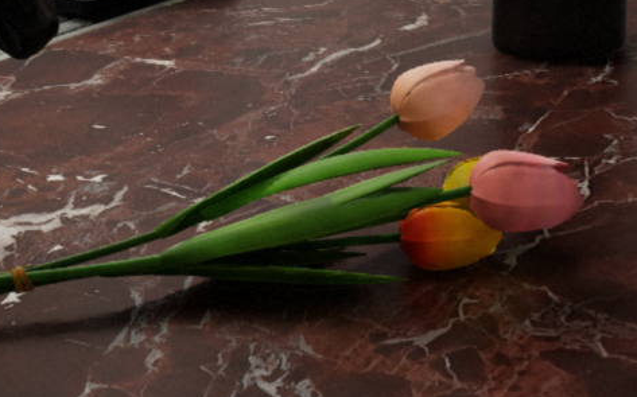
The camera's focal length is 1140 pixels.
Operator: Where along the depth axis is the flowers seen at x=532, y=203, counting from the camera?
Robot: 464 mm
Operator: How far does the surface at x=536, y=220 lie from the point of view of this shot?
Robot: 470 mm
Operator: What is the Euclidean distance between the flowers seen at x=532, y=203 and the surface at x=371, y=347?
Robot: 88 mm
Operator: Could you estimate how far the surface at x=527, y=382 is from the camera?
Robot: 424 mm
